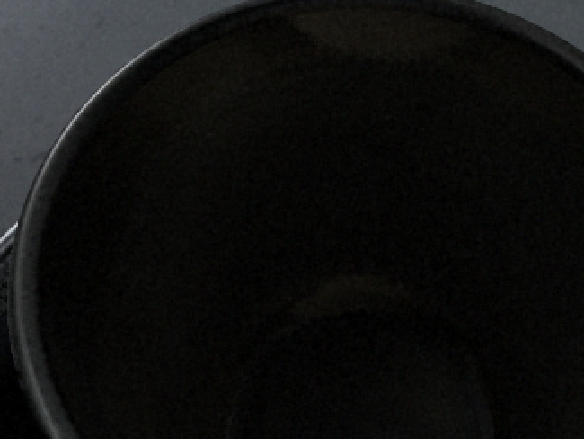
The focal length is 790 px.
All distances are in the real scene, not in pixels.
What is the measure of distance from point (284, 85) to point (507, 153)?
3.1 cm

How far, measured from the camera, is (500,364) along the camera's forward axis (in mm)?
134

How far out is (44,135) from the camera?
285mm

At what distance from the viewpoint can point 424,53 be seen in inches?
3.84

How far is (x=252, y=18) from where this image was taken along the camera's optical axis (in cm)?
9.1

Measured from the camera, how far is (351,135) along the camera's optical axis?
0.375 feet

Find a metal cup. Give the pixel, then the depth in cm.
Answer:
(514,317), 12.9 cm

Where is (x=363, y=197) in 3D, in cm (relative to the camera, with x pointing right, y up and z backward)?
(1.2, 0.4, -12.8)

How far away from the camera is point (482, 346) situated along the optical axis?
0.450 ft

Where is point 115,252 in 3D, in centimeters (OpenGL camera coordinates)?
(-2.1, -0.4, -9.8)

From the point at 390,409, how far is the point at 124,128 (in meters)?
0.07

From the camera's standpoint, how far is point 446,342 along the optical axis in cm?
14.2

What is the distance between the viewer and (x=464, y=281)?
0.14 m
